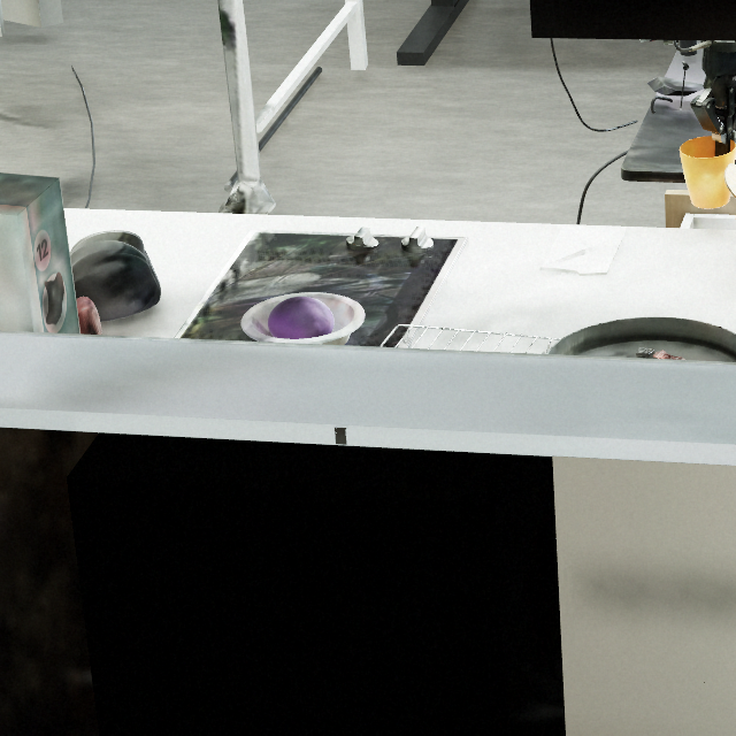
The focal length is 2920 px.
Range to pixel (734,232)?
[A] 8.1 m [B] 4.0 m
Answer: B
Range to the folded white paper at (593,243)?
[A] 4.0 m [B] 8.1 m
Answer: A
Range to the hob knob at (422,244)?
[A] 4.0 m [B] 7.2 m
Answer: A
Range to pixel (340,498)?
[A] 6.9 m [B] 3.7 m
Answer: B
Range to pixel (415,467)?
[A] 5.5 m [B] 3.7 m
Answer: B
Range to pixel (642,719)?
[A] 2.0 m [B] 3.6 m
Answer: B
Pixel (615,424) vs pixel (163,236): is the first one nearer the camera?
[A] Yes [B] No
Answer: A
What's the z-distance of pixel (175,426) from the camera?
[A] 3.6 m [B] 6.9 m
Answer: A
